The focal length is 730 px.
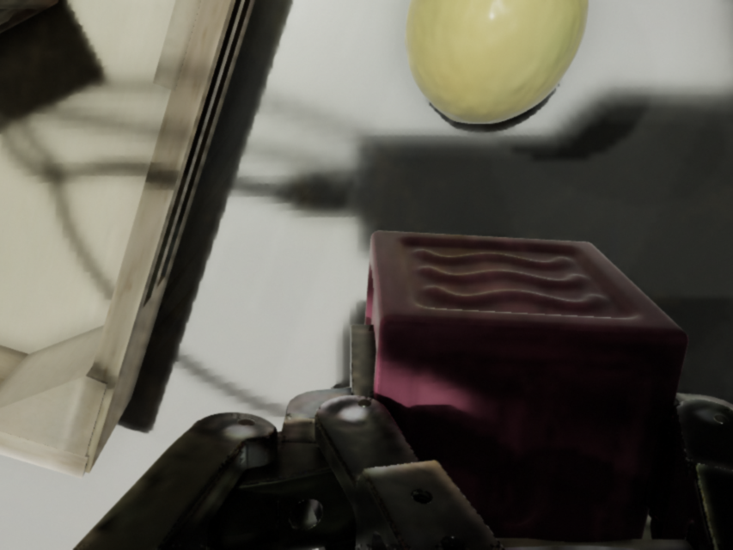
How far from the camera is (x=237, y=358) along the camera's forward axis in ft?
0.933

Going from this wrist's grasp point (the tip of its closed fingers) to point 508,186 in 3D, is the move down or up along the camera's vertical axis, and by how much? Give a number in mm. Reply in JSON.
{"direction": "up", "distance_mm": 52}

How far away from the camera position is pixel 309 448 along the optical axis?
0.118 m

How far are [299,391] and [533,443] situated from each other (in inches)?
6.75

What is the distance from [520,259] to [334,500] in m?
0.068

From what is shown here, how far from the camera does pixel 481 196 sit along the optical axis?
265 mm

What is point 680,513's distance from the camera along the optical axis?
10.6 centimetres

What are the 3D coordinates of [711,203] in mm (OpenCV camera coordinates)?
(125, -26, 268)

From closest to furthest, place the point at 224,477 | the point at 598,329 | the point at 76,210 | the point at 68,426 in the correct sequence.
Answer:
the point at 224,477 < the point at 598,329 < the point at 68,426 < the point at 76,210

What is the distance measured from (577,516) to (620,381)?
1.12 inches

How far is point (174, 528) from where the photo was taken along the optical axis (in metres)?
0.089

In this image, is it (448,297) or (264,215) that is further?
(264,215)

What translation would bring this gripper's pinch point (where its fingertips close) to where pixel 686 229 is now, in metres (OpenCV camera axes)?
(0.092, -0.037, 0.104)

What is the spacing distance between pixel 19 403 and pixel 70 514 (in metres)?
0.099

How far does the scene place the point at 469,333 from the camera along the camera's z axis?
0.397 ft

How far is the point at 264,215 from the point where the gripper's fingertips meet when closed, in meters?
0.124

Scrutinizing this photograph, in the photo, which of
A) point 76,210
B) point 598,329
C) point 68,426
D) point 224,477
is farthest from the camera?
point 76,210

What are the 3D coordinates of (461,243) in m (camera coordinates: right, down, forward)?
(0.021, -0.007, 0.165)

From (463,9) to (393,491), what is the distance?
146 mm

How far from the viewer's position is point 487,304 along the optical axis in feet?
0.433

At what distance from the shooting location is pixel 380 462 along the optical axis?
104 millimetres

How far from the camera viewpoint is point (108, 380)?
229 mm

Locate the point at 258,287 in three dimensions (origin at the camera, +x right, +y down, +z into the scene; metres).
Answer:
(-0.041, 0.005, 0.274)

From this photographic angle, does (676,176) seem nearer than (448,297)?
No

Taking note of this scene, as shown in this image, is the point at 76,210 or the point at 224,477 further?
the point at 76,210

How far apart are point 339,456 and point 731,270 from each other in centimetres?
22.3

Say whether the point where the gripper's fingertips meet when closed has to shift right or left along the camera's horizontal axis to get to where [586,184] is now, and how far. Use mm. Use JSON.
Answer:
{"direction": "right", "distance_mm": 53}
